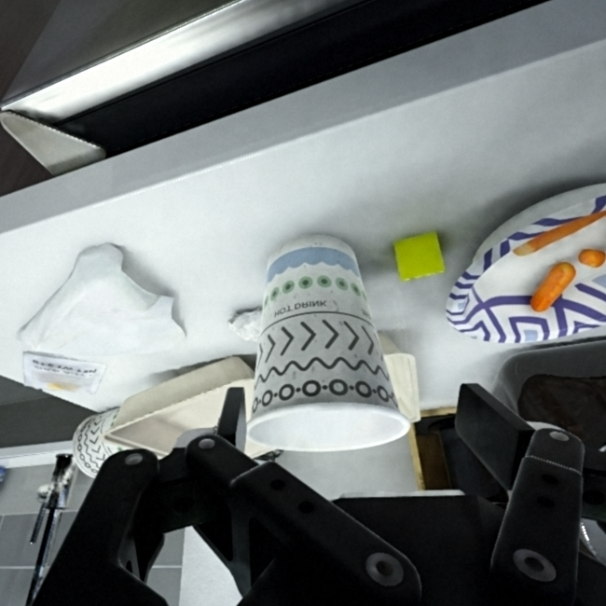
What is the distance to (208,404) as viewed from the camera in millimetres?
454

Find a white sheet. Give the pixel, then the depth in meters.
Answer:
[74, 325], 0.270 meters

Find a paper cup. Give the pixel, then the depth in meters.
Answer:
(300, 389), 0.177 meters

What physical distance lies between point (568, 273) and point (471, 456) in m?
0.360

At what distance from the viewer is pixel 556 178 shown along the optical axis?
8.53 inches

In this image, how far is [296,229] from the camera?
9.38 inches

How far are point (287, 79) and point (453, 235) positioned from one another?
13.4cm

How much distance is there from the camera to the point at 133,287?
0.247 m

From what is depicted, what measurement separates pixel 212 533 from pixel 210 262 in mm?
188

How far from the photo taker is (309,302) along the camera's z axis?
208 millimetres

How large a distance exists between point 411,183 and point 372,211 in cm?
2.6

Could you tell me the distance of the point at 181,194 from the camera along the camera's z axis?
21.0cm

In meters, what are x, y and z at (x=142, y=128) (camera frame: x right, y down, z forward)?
(-0.095, -0.102, 0.226)

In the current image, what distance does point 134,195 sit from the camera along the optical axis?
0.685 ft

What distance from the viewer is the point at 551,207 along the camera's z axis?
8.40 inches

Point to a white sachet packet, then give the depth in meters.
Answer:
(78,379), 0.414 meters

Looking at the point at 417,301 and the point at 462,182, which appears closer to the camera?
the point at 462,182

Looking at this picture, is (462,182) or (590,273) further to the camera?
(590,273)

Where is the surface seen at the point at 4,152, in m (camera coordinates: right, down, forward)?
(-0.243, -0.122, 0.305)

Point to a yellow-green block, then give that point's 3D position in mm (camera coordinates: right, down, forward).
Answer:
(427, 251), at (75, -31, 240)

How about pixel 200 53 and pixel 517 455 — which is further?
pixel 200 53
